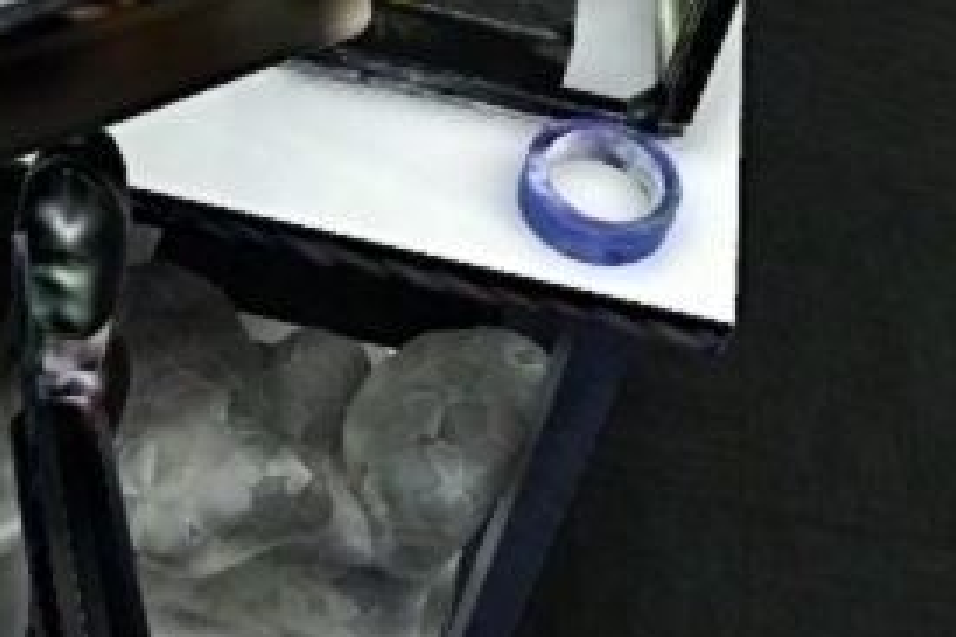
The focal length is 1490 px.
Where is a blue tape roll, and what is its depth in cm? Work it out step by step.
Position in the image: (653, 162)
Edges: (522, 166), (675, 217)
Size in pixels = √((675 - 522)² + (217 - 166)²) = 161 px
Actual size ≈ 9.9 cm
Distance from the camera = focal length × actual size / size in pixels = 1490 × 9.9 / 161 = 91.6 cm
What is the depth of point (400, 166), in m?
0.924
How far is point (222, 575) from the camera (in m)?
1.203
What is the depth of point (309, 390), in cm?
116.8
